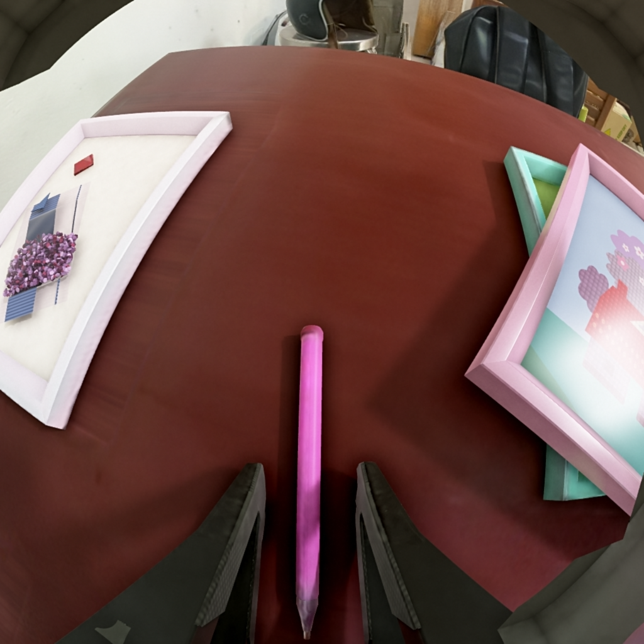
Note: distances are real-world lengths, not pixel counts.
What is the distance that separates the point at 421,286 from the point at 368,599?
0.368 ft

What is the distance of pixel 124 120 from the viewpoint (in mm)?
168

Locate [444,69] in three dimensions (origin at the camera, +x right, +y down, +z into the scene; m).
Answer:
(0.110, -0.227, 0.225)

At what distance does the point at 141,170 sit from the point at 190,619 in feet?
0.65

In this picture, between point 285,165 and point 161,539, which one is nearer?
point 161,539

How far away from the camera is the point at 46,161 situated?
0.16m

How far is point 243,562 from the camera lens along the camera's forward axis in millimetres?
74

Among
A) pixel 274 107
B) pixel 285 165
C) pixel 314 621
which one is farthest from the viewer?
pixel 274 107

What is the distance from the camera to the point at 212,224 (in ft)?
0.47

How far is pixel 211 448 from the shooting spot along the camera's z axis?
10.4cm

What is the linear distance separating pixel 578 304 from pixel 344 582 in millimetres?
135

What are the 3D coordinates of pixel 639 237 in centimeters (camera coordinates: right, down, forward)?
(18.5, -4.9, 12.7)

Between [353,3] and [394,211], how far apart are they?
3.096 ft

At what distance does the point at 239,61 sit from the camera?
22.4 centimetres

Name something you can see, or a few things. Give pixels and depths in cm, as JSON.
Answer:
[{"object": "pink writing utensil", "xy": [305, 453], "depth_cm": 9.7}]

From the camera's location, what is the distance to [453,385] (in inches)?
4.46

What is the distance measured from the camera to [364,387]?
11.3 centimetres

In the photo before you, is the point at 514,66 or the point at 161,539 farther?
the point at 514,66
